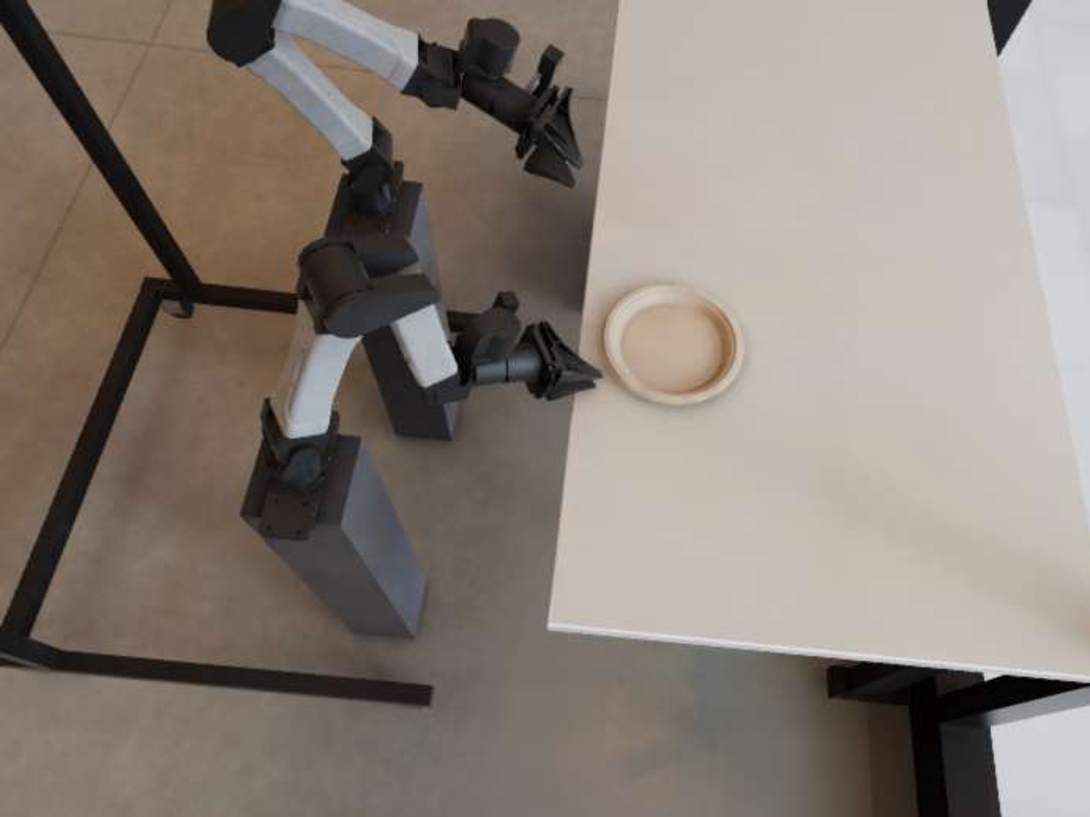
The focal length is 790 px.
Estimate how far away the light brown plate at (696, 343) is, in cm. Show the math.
Physical span ≈ 22.5 cm
Edges: (608, 312), (734, 375)
Apparent span = √((734 - 608)² + (375 - 312)²) = 141 px
Depth = focal length · physical span / apparent span = 790 · 22.5 / 141 = 126.1 cm
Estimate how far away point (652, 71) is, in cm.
153.8
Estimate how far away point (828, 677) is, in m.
1.793
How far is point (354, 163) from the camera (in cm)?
120.6
